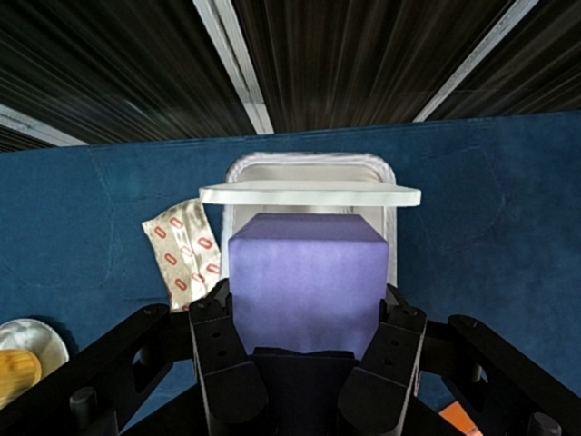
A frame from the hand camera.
Identify the one closer to the camera: point (310,286) or point (63,172). -> point (310,286)
Report the depth value at point (107,213). (Unit: mm) Number only. -> 404
Find the distance between point (326,143) and the camera. (Unit: mm) Number only. -> 391
What is the distance between the camera and point (177,222)? (Unit: mm) Number only. -> 380
